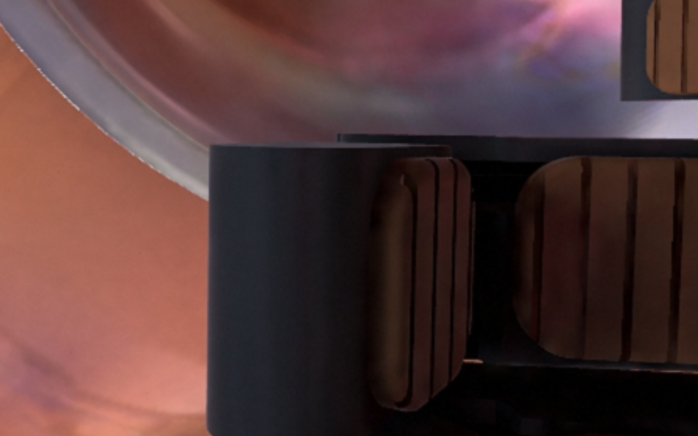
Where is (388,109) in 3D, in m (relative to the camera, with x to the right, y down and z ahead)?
(0.010, -0.027, 0.187)

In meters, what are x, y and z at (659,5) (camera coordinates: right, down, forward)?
(0.051, -0.036, 0.127)

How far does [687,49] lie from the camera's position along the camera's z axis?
125 mm

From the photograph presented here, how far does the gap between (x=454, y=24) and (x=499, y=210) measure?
14.1 cm

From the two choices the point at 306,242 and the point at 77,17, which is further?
the point at 77,17

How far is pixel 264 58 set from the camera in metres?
0.18

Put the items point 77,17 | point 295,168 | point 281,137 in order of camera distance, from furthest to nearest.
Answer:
point 281,137 > point 77,17 > point 295,168

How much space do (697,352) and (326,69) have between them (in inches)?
5.24

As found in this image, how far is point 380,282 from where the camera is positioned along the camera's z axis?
0.05 metres

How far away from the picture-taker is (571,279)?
6.6 centimetres

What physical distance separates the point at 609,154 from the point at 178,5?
0.396ft

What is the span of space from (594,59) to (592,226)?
14.5 centimetres

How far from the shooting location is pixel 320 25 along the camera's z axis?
18.8 cm

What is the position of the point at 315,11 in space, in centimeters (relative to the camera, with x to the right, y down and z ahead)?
(-0.9, -5.3, 18.8)

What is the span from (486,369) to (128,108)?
8.0cm

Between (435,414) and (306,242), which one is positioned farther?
(435,414)

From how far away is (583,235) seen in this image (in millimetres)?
67

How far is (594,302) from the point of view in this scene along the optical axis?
0.219 ft

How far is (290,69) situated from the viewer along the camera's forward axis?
18.0 cm

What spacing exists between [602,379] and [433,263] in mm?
35

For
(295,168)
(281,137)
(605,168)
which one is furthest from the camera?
(281,137)

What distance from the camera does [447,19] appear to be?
0.659 ft

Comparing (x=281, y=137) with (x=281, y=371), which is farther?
(x=281, y=137)
